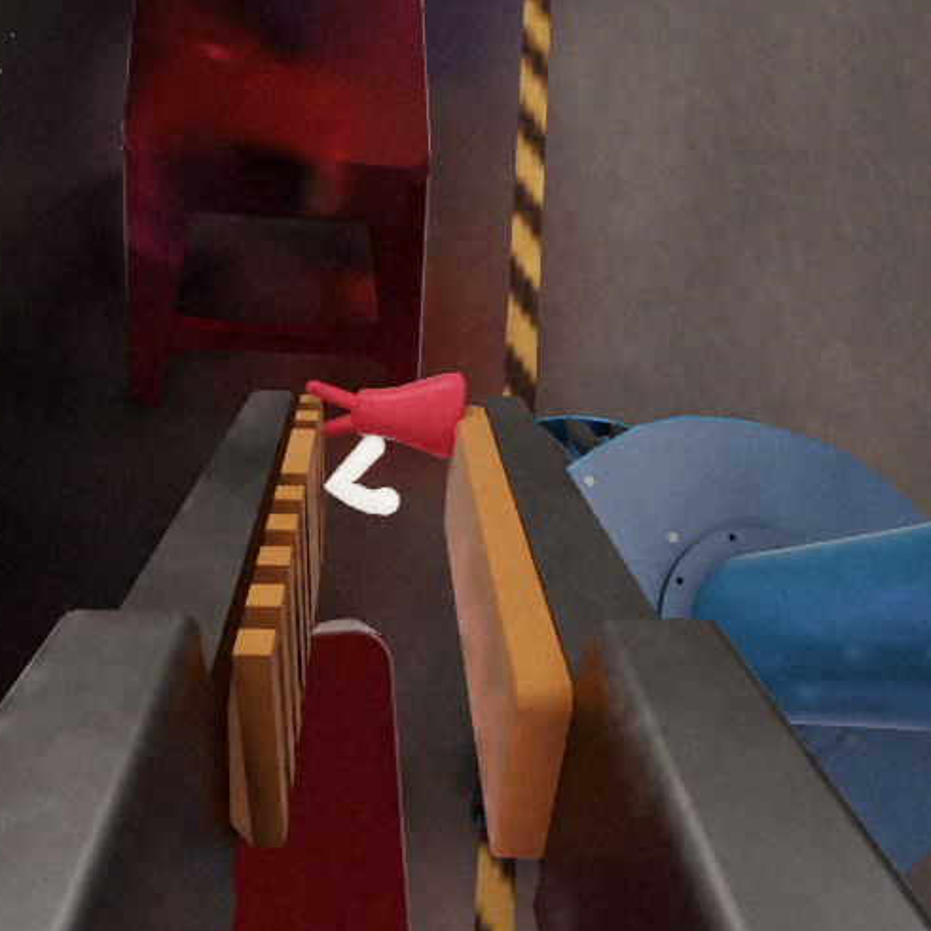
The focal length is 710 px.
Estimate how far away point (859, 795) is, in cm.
76.5
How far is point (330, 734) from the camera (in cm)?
51.6
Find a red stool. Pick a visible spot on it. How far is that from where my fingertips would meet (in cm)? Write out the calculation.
Where the fingertips would meet: pixel (386, 464), depth: about 7.4 cm
Red stool: pixel (325, 99), depth: about 66.4 cm
Ahead = object depth - fingertip depth = 66.4 - 7.4 = 59.0 cm
Right of the fingertips: about -6.6 cm
Down from the fingertips: about -34.5 cm
Distance = sqrt(ahead^2 + right^2 + down^2) = sqrt(59.0^2 + (-6.6)^2 + (-34.5)^2) = 68.7 cm
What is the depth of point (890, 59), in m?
1.476
